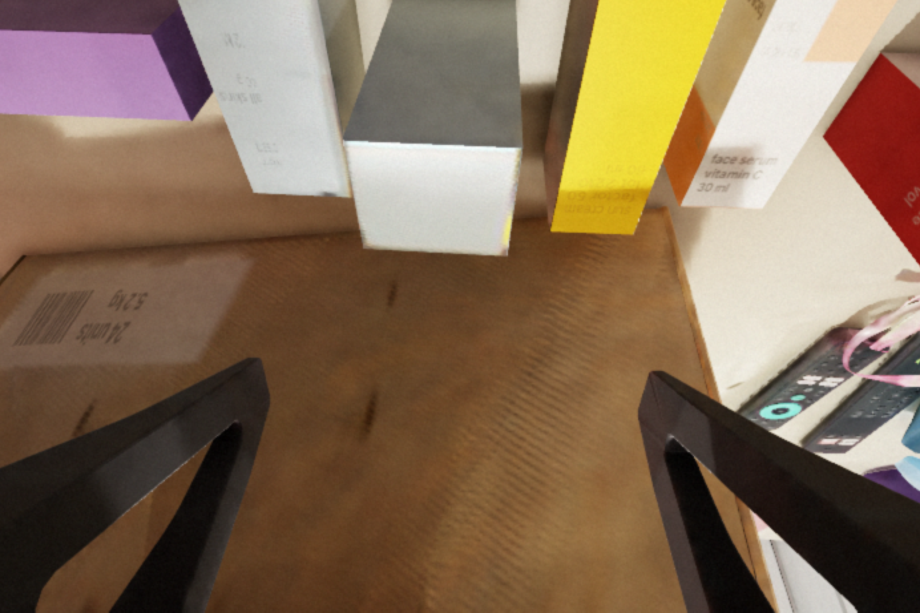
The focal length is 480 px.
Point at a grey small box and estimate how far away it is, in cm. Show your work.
Location: (442, 108)
Endpoints: (349, 117), (522, 126)
Apparent size = √((522 - 349)² + (126 - 117)²) = 173 px
Real size ≈ 5.3 cm
Depth = focal length × real size / apparent size = 480 × 5.3 / 173 = 14.7 cm
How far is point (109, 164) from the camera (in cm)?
29.8
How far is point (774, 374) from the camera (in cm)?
42.9
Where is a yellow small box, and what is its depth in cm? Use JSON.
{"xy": [625, 32], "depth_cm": 16.2}
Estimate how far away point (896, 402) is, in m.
0.427
